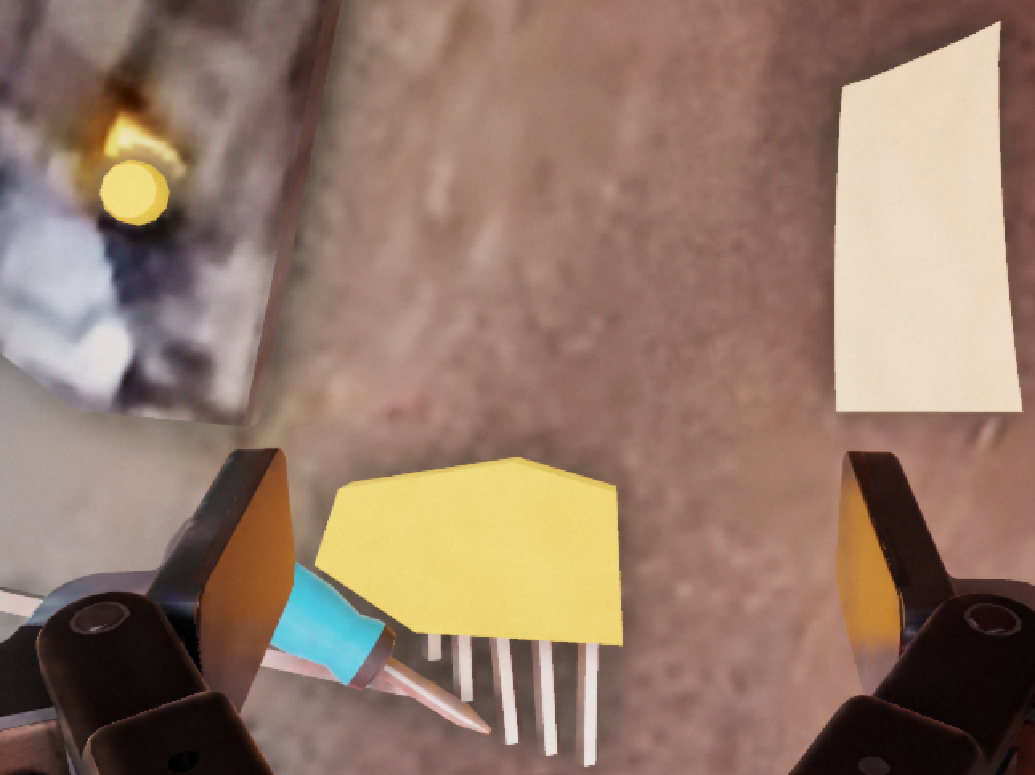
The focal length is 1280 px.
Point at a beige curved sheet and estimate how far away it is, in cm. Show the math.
Pixel: (931, 114)
Edge pixels: (918, 57), (929, 410)
Apparent size = √((929 - 918)² + (410 - 57)²) = 353 px
Actual size ≈ 8.8 cm
Distance from the camera = focal length × actual size / apparent size = 1280 × 8.8 / 353 = 31.9 cm
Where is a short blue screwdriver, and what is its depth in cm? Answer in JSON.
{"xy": [355, 663], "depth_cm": 31.1}
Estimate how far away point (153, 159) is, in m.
0.30
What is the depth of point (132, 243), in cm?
30.6
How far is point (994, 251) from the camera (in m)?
0.32
